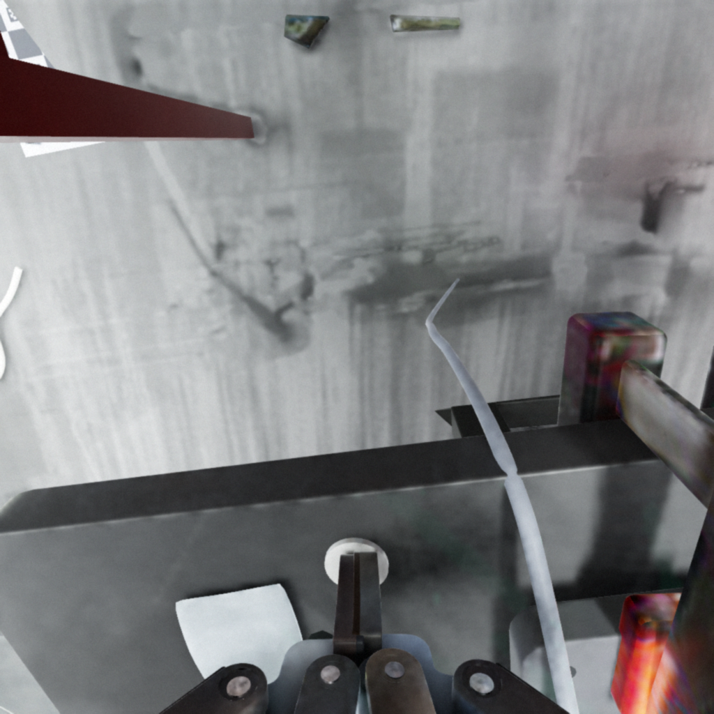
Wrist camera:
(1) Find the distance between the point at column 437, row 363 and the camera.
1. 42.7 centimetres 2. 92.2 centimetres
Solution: 2.
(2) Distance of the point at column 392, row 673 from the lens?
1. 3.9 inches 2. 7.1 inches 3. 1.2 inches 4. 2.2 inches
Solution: 1.
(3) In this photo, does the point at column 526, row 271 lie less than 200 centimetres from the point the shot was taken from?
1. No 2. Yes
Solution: 2.
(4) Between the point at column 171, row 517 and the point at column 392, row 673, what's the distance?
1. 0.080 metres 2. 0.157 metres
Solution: 1.
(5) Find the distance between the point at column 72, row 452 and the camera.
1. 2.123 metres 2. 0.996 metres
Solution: 2.
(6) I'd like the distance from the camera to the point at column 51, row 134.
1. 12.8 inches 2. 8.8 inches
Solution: 2.
